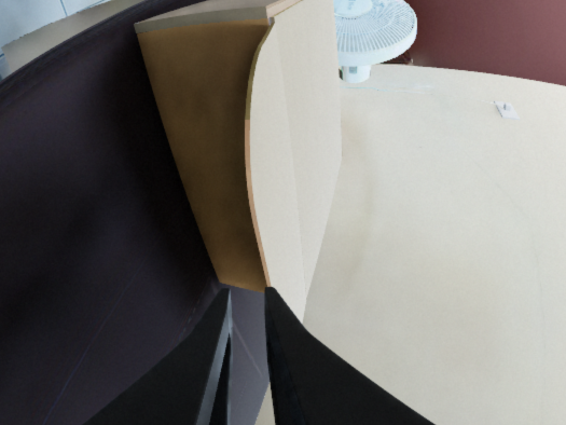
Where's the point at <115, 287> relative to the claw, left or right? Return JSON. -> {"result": "left"}
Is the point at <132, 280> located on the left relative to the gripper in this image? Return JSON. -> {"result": true}
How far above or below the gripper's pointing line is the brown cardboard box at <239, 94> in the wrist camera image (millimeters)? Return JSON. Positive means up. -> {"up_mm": 57}
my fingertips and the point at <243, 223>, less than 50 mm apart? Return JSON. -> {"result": false}
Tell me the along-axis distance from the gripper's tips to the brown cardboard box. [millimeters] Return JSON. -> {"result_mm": 77}
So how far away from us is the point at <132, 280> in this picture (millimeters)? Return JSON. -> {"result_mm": 168}
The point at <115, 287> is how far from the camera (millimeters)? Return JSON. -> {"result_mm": 156}
